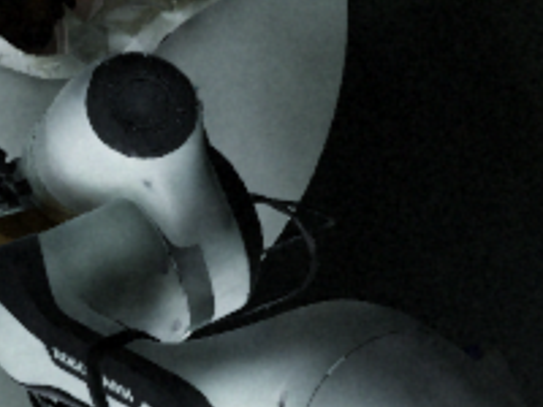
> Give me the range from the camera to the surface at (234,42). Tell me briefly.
Estimated at 1.68 meters.
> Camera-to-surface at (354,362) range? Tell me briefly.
About 0.97 meters.
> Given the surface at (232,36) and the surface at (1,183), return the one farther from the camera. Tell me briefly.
The surface at (232,36) is the more distant one.
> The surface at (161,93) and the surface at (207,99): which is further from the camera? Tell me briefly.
The surface at (207,99) is the farther one.
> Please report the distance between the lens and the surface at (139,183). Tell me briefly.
Roughly 1.16 meters.
